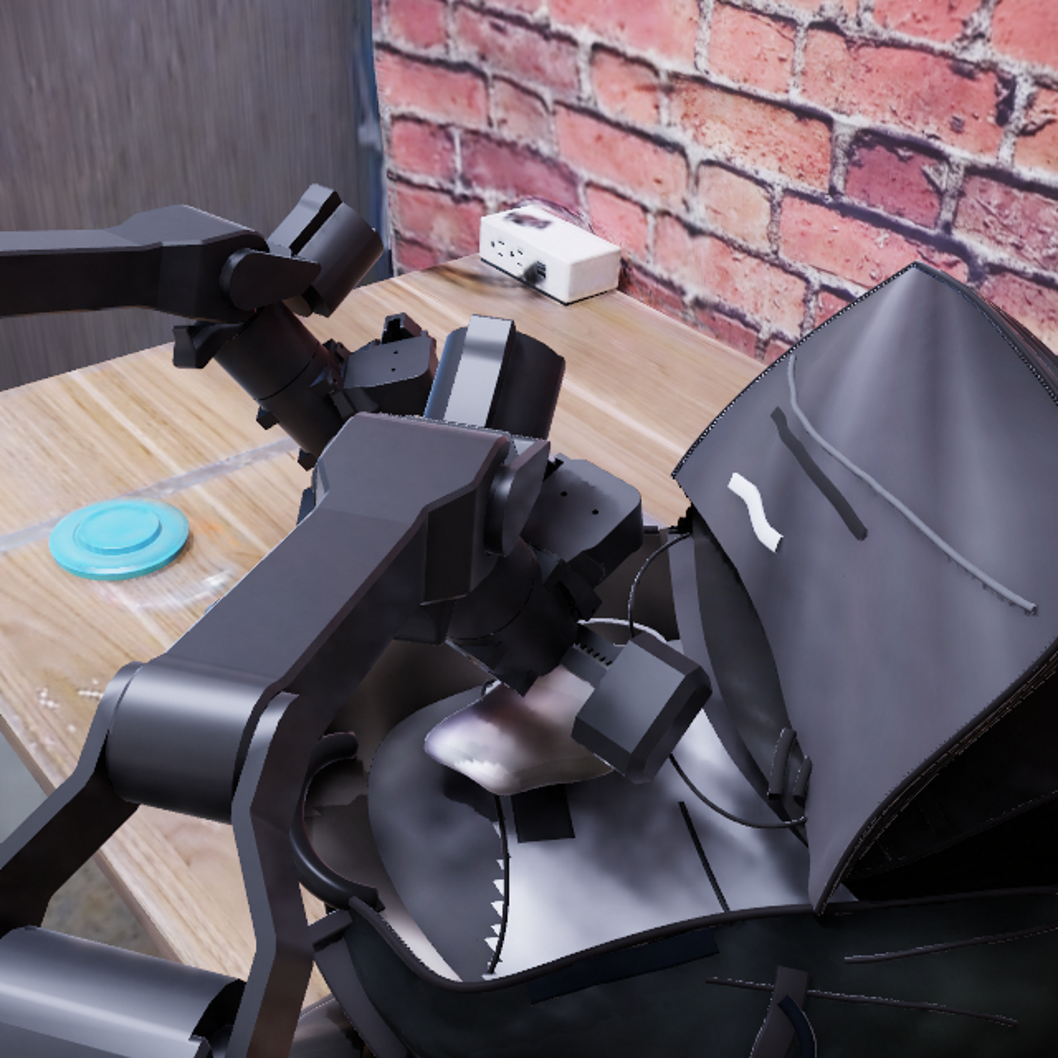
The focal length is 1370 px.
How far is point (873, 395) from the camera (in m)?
0.66
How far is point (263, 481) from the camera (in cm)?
107.1
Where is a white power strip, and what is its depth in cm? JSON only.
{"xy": [533, 252], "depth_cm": 135.6}
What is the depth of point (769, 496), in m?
0.71
